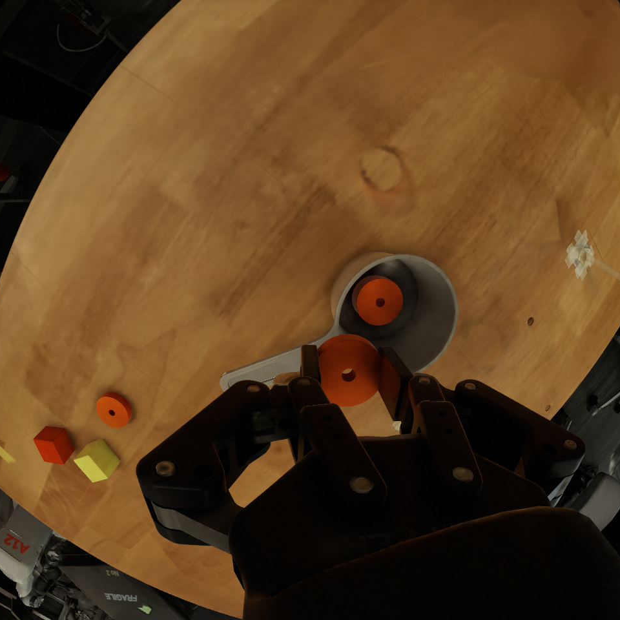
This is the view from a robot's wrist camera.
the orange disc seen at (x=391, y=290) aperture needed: 1.4 inches.
